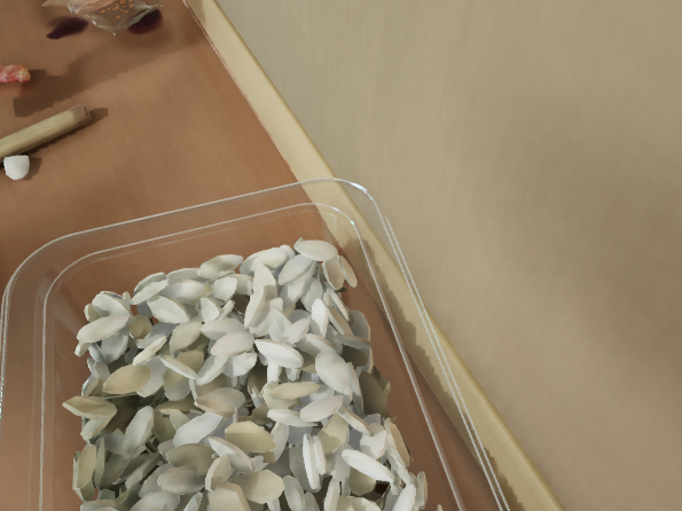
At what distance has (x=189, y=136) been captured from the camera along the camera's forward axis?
35.9cm

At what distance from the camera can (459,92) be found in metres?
0.159

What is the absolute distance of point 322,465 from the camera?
0.644 feet

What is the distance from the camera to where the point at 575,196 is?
0.131 metres

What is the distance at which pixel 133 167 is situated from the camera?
34.7 centimetres

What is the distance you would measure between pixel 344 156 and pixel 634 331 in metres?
0.155

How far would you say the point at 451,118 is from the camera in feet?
0.549

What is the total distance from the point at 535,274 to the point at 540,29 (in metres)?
0.065

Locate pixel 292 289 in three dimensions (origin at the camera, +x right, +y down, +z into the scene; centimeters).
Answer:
(-1.9, 1.3, 25.0)

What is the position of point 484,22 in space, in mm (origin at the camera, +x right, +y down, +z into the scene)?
(34, -55, 137)

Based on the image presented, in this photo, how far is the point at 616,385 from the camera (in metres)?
0.145

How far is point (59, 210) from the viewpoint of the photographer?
0.331 m

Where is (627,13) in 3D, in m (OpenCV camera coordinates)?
(0.051, -0.043, 0.100)

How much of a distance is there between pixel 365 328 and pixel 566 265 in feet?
0.357

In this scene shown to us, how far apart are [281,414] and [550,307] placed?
9.9 cm

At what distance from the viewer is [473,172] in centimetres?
16.7
